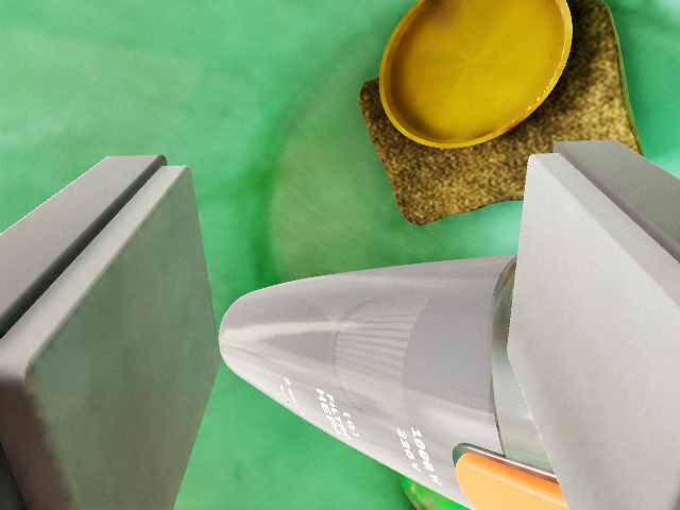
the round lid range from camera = 23.6 centimeters.
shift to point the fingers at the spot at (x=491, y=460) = 3.8 centimeters right and 9.0 centimeters down.
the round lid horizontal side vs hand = Right.
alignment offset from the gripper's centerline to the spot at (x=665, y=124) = 13.3 centimeters right and 2.9 centimeters down.
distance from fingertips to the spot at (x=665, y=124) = 23.0 centimeters.
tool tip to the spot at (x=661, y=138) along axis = 18.5 centimeters.
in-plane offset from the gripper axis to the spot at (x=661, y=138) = 13.2 centimeters right and 3.5 centimeters down.
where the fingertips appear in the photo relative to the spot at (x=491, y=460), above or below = Above.
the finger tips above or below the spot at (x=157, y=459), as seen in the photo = Above.
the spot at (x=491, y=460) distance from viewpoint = 15.9 centimeters.
